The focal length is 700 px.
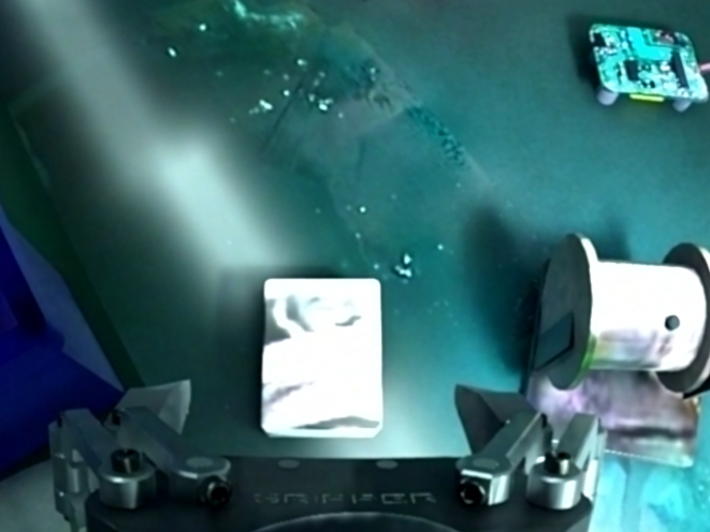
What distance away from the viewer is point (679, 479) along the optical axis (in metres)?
0.28

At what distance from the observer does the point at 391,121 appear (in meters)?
0.33

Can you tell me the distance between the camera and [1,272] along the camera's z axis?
2.031ft

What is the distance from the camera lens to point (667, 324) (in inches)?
9.30

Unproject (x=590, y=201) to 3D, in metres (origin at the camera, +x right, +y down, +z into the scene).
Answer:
(0.114, -0.030, 0.321)

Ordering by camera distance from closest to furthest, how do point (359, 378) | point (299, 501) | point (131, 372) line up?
point (299, 501)
point (359, 378)
point (131, 372)

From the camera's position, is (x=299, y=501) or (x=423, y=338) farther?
(x=423, y=338)

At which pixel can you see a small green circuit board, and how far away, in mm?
(676,75), 326 mm

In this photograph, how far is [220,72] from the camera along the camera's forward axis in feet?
1.10

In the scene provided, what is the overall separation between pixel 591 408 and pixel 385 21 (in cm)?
21.7

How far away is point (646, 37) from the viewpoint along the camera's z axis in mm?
333

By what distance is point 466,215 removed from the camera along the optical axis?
0.32 m

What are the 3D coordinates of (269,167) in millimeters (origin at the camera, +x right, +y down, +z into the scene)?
(-40, -46, 318)

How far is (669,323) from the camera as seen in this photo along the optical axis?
0.23 meters

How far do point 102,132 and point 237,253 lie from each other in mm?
95

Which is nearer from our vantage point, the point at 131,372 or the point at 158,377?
the point at 158,377

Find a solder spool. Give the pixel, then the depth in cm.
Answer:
(613,311), 23.8 cm

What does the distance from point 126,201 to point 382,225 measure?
0.12 metres

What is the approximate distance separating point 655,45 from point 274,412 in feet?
0.87
